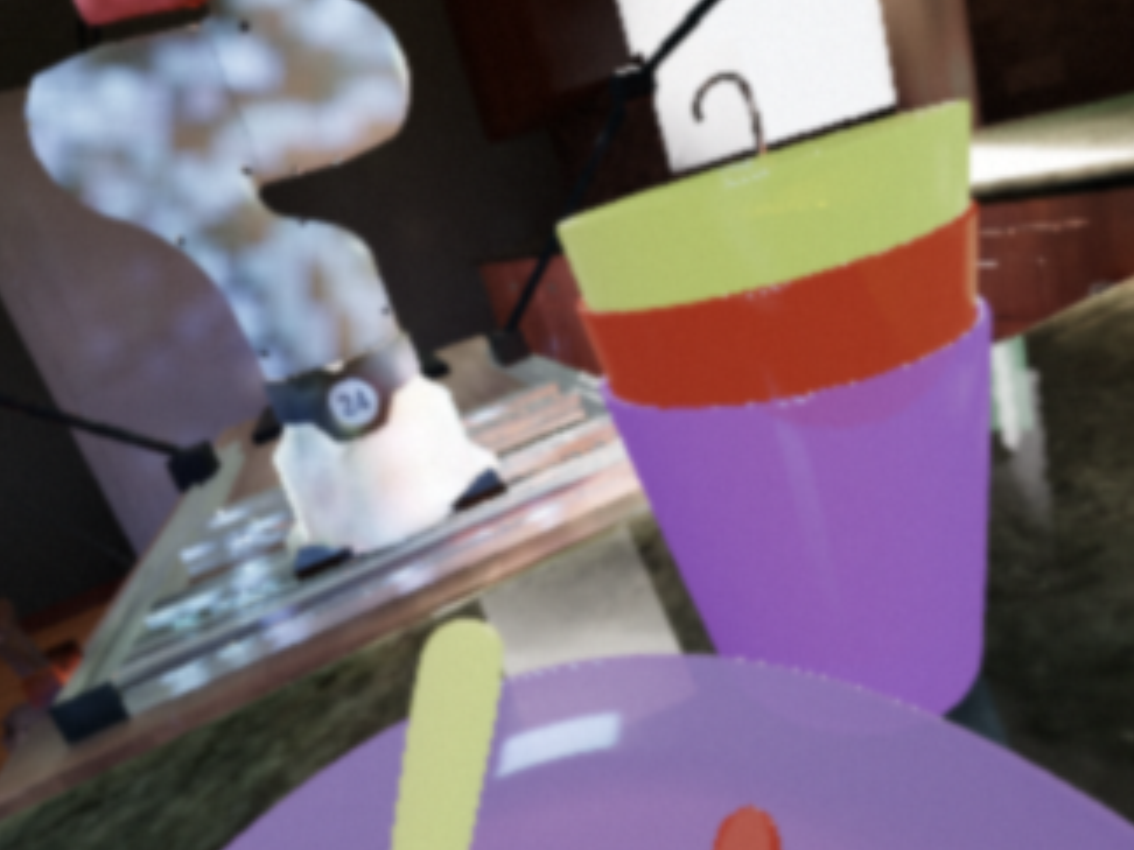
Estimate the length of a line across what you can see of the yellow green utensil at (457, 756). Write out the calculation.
Actual size ≈ 1.7 cm
Endpoints: (406, 747), (486, 761)
Size in pixels = sqrt((486 - 406)^2 + (761 - 747)^2) = 81 px
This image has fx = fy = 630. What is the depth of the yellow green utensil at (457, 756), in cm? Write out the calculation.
Distance from the camera = focal length * actual size / size in pixels = 630 * 1.7 / 81 = 13.2 cm
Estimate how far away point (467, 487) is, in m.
0.518
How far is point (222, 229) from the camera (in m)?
0.425
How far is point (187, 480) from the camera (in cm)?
84.2
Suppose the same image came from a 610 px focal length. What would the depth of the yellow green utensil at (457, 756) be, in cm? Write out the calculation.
Distance from the camera = focal length * actual size / size in pixels = 610 * 1.7 / 81 = 12.8 cm
